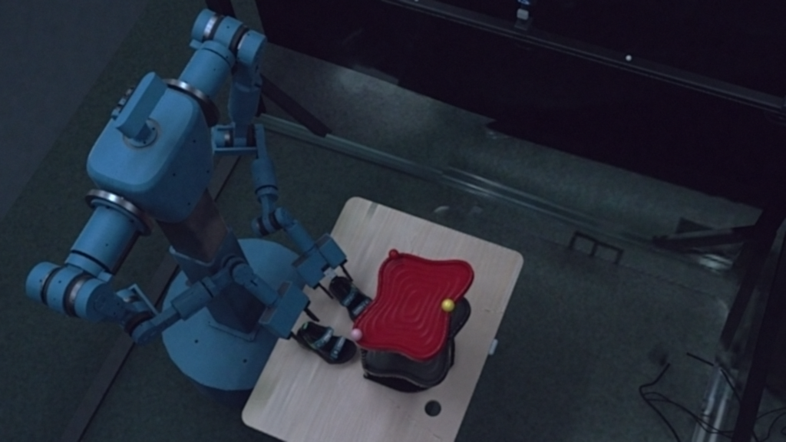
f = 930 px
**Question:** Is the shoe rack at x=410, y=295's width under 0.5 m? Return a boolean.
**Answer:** True

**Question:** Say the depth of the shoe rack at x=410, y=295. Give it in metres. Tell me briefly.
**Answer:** 2.4 m from the camera.

